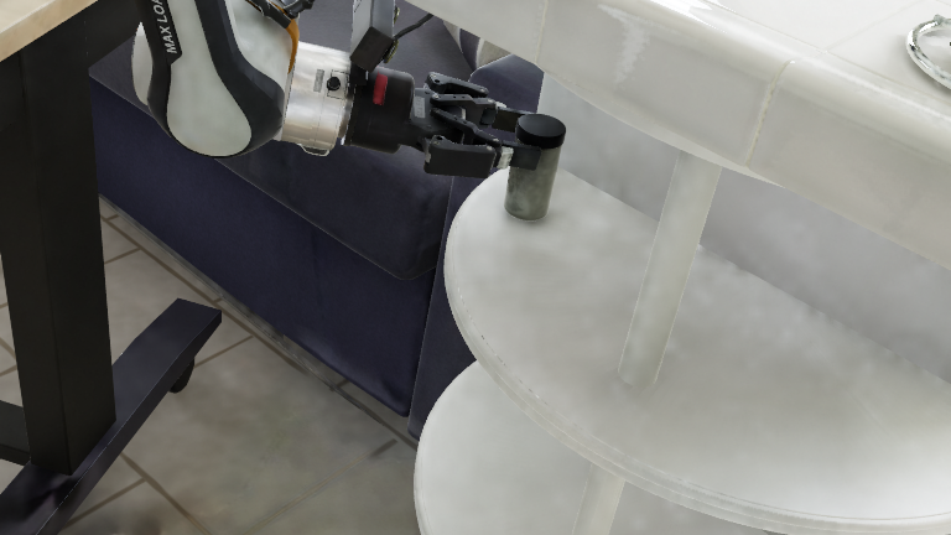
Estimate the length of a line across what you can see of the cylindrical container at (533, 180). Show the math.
Real span ≈ 4.2 cm
Edge pixels: (509, 175), (553, 185)
Span in pixels = √((553 − 509)² + (185 − 175)²) = 45 px
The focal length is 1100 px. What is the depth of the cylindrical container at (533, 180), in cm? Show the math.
Depth = focal length × real span ÷ span in pixels = 1100 × 4.2 ÷ 45 = 102.7 cm
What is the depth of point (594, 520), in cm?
94.8
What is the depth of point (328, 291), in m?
1.677
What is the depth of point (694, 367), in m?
0.888
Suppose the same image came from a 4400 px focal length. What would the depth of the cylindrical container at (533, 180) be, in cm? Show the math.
Depth = focal length × real span ÷ span in pixels = 4400 × 4.2 ÷ 45 = 410.7 cm
